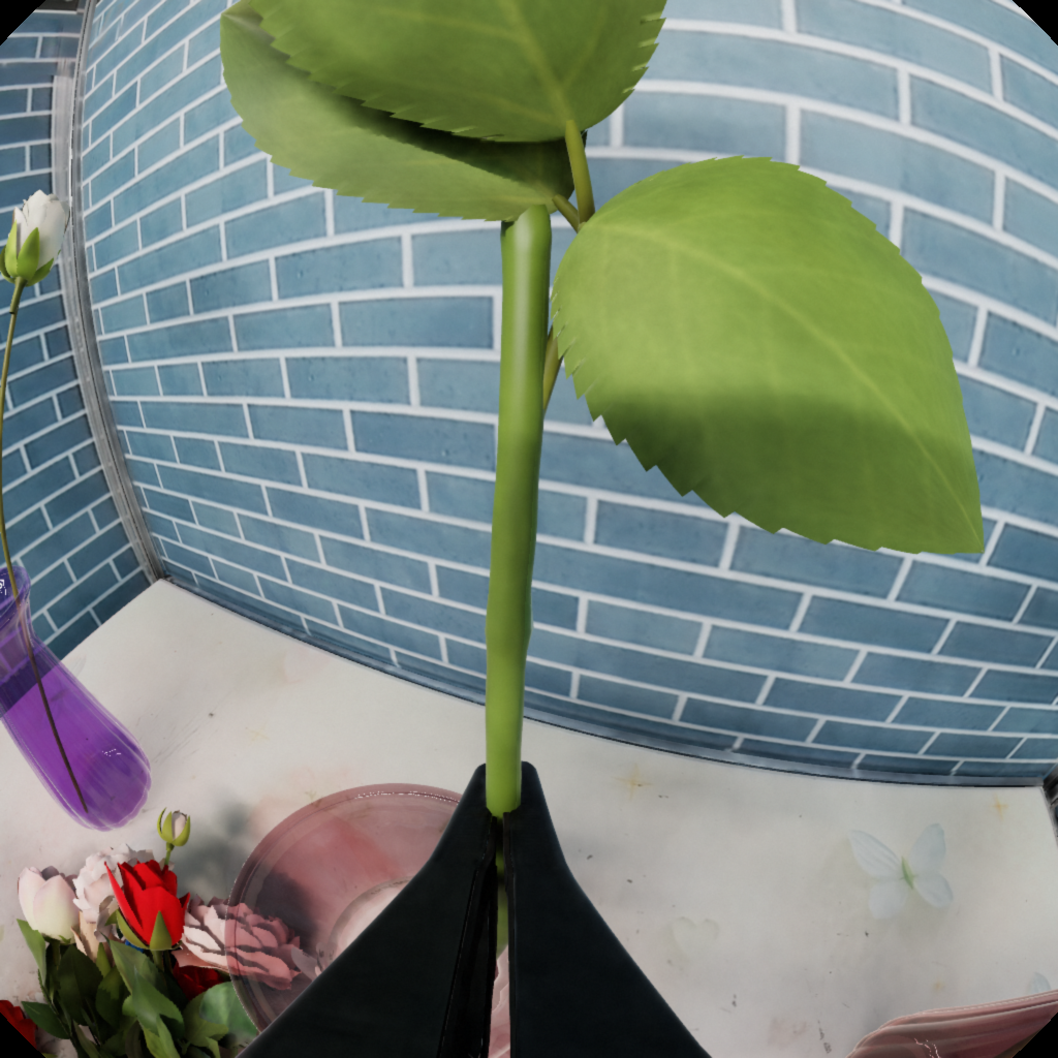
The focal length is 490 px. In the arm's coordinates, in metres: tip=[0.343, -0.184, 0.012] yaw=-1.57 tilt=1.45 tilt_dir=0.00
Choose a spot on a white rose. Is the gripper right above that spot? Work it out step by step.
White rose: at (41, 261)
Where the gripper would land: (512, 867)
Gap right in the image ≈ -0.299 m
Gap up in the image ≈ 0.171 m
Image right, in the arm's axes = (cos(yaw), sin(yaw)) = (cos(-1.57), sin(-1.57)) = (0.001, -1.000)
Image up, in the arm's axes = (-sin(yaw), cos(yaw)) = (1.000, 0.001)
Move = gap right × image right + gap up × image up = -0.299 × (0.001, -1.000) + 0.171 × (1.000, 0.001) = (0.171, 0.299) m
Target = tip + move = (0.343, -0.184) + (0.171, 0.299) = (0.514, 0.115) m
Distance to move = √(0.171² + 0.299²) = 0.344 m
Lined up (within 0.02 m)? 0.344 ≥ 0.02, so no
